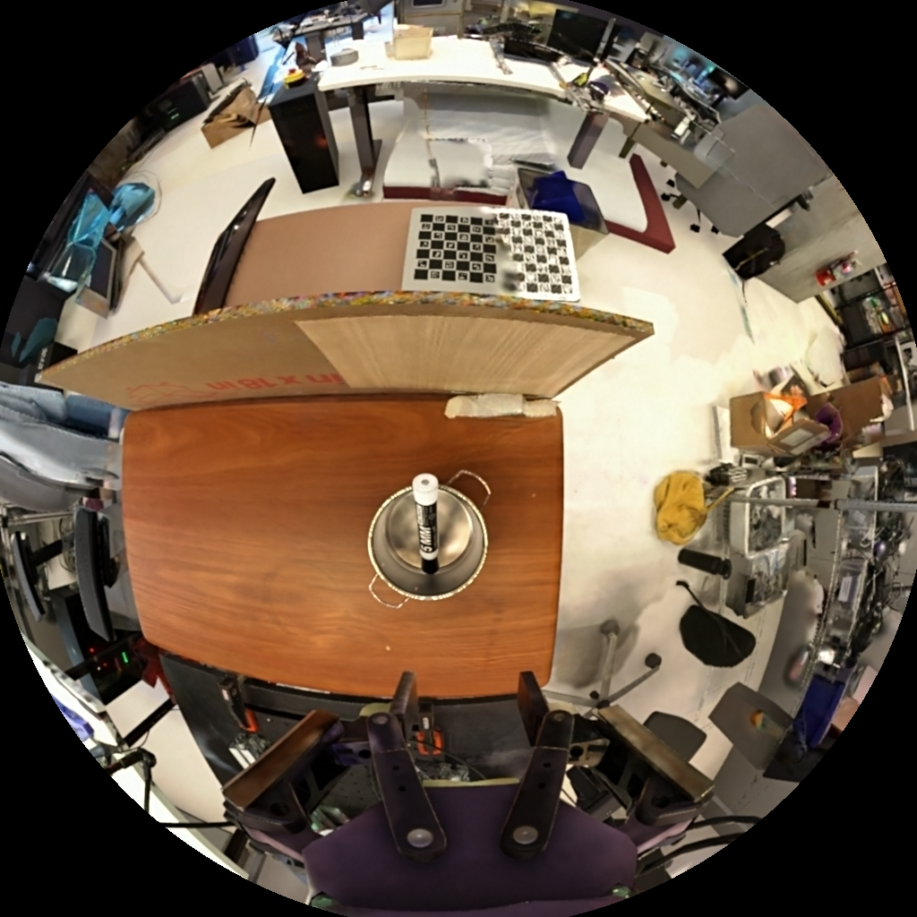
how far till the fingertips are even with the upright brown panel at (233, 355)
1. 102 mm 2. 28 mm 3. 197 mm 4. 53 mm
4
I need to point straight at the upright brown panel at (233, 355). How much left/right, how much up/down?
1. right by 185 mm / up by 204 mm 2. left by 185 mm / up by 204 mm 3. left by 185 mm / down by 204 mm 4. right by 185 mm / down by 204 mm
2
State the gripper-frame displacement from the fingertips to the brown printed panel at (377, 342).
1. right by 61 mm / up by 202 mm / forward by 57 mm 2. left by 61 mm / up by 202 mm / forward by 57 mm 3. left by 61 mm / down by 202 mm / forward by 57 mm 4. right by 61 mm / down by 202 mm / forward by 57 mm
2
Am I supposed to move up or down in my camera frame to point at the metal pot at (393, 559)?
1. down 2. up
2
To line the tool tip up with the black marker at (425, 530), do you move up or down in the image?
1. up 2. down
1
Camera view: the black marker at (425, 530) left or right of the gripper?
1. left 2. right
1
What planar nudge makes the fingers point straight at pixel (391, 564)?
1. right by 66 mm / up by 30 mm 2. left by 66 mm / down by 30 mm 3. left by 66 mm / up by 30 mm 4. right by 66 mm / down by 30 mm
3
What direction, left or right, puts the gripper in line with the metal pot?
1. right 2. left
2
